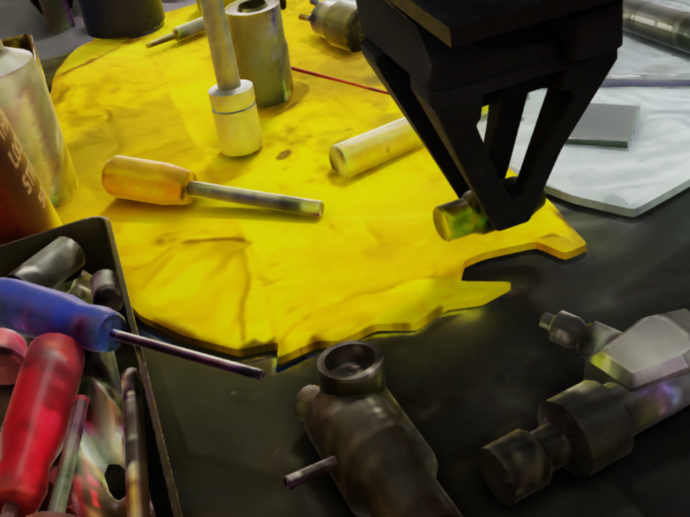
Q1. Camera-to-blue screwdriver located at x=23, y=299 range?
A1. 31.2 cm

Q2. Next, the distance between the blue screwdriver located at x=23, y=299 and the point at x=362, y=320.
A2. 12.2 cm

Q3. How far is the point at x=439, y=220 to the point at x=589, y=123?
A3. 12.7 cm

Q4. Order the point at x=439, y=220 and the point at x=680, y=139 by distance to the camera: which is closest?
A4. the point at x=439, y=220

